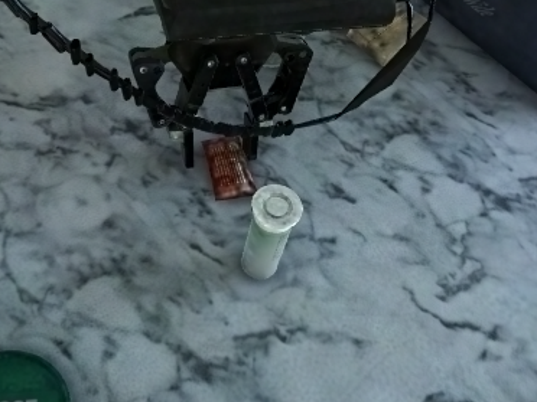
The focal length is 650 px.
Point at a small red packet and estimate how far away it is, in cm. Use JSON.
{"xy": [224, 153], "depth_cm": 55.8}
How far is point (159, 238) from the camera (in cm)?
51.7
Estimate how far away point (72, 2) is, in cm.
65.6
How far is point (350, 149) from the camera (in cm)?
58.5
